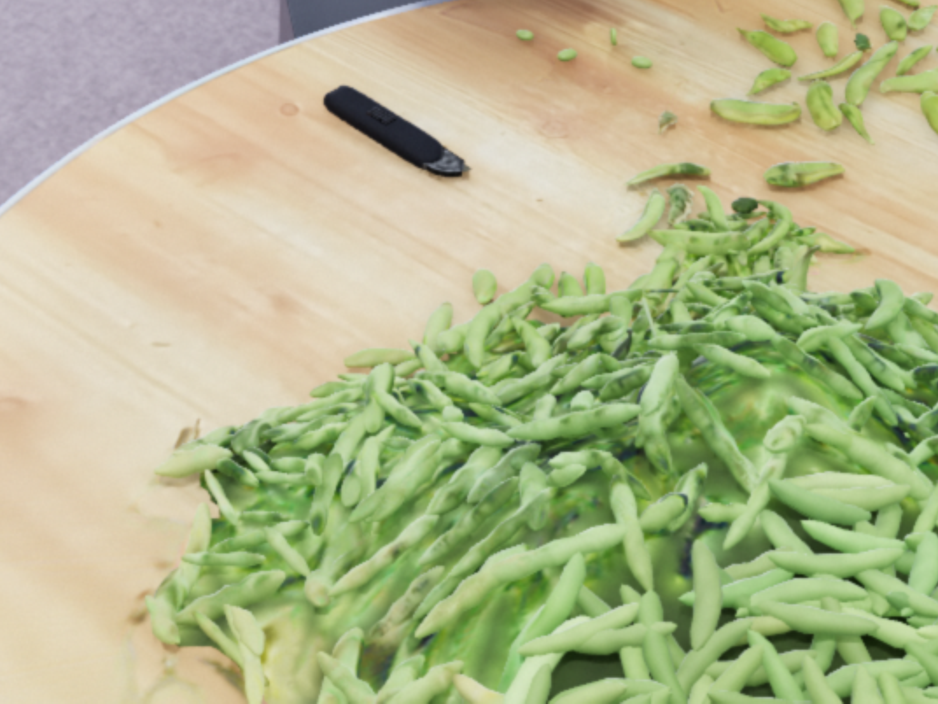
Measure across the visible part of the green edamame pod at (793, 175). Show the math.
Actual size ≈ 2.9 cm
Edge pixels: (763, 175), (811, 175)
Size in the image = 811 − 763 = 48 px
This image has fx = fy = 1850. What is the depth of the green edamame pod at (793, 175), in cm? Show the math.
Depth = focal length × actual size ÷ size in the image = 1850 × 2.9 ÷ 48 = 111.8 cm
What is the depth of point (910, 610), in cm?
76.1
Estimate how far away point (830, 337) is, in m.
0.879
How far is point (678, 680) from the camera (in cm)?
75.3
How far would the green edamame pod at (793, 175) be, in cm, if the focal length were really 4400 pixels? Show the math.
Depth = focal length × actual size ÷ size in the image = 4400 × 2.9 ÷ 48 = 265.8 cm
